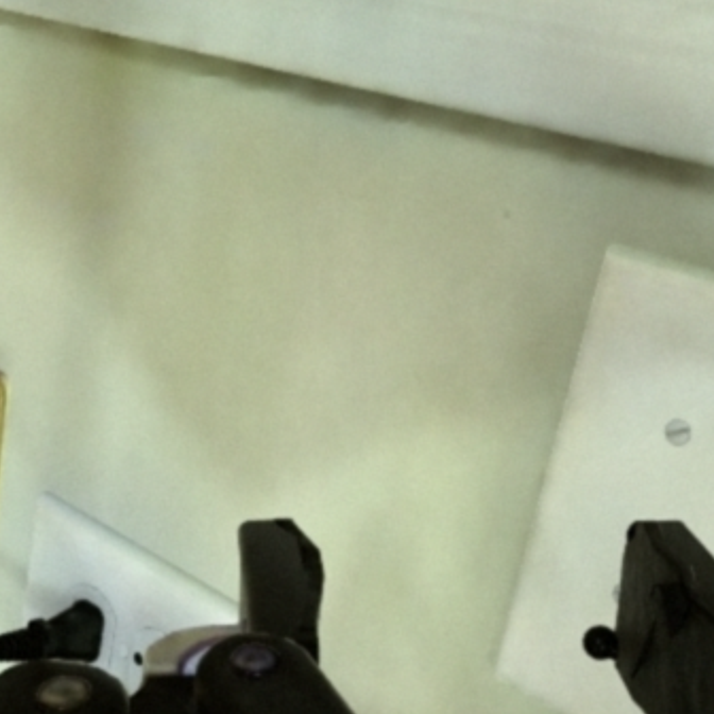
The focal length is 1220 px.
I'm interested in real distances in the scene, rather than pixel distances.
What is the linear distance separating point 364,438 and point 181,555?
9.7cm

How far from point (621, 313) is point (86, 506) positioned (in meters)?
0.23

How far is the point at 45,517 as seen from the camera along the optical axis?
0.47 meters

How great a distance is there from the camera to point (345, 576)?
1.266ft

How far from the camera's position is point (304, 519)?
1.293 feet

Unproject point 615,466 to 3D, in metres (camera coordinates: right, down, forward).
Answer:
(0.066, 0.028, 0.319)

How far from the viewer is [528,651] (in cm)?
33.9

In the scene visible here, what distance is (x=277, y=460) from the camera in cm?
39.9

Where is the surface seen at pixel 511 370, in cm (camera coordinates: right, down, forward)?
(4.2, 0.4, 34.4)

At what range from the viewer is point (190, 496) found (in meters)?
0.43

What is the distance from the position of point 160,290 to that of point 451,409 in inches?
4.90

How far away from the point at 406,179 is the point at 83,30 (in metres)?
0.15

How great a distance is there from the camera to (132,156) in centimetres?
42.8

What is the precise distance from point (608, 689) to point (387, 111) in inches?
6.82

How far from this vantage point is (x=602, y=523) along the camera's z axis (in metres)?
0.32

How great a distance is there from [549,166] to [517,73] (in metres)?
0.03

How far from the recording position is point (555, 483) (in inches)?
13.01

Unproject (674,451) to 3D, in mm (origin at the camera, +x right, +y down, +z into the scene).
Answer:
(78, 24, 310)
